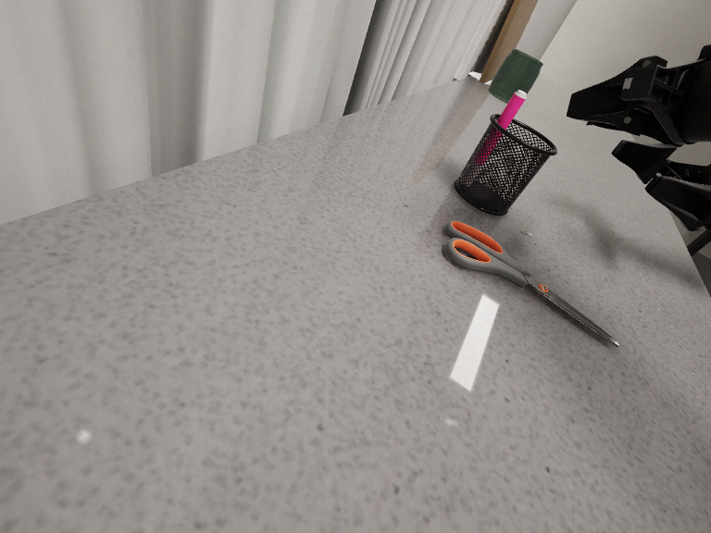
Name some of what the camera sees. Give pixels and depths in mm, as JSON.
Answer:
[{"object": "black mesh bin", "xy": [476, 202], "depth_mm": 509}, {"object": "pink pen", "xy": [513, 110], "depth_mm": 475}]

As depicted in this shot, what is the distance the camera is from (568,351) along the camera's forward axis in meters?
0.360

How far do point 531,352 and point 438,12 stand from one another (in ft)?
2.275

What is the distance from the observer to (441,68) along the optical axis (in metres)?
0.935

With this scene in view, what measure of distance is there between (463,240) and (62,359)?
34.6 centimetres

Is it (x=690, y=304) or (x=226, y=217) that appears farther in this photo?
(x=690, y=304)

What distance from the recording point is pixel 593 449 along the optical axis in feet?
0.932

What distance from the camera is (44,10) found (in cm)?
21.6

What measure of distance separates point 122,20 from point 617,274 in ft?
1.975

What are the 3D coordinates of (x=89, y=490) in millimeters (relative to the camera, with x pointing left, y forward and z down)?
(113, 165, 95)

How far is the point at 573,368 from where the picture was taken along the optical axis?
344 millimetres

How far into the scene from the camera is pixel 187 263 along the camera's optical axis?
272 millimetres

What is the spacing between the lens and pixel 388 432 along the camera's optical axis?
0.768 feet

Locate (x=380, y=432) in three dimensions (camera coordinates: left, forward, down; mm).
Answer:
(-15, 232, 99)

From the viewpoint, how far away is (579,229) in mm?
595

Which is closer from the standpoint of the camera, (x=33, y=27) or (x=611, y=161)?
(x=33, y=27)

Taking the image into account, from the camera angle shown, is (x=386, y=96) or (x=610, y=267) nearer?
(x=610, y=267)

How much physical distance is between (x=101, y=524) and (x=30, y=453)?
0.145 feet
